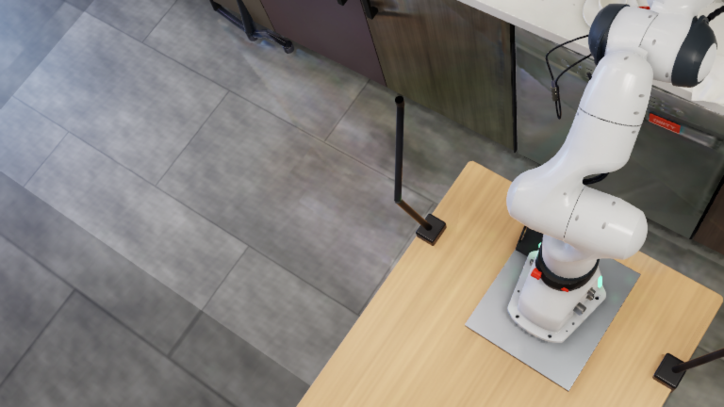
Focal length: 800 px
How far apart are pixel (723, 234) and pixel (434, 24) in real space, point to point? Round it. 1.0 m
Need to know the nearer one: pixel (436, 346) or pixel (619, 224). pixel (619, 224)
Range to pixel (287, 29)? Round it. 3.0 m
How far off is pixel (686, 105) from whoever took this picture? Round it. 1.8 m
